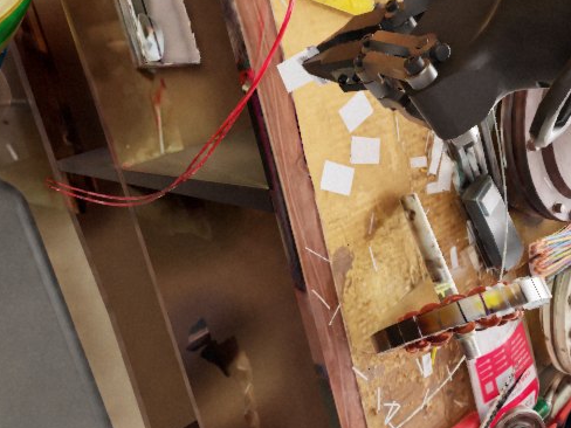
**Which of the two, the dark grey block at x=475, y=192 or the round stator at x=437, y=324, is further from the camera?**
The dark grey block.

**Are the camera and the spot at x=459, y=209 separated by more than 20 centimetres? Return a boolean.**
True

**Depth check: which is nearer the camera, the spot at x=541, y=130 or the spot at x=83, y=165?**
The spot at x=541, y=130.

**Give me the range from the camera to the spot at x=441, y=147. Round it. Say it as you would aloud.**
Forty-five centimetres.

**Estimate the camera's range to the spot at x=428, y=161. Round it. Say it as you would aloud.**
Forty-five centimetres.

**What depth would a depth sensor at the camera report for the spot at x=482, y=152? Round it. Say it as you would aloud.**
Forty-seven centimetres.

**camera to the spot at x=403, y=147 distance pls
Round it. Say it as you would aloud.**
Forty-three centimetres.

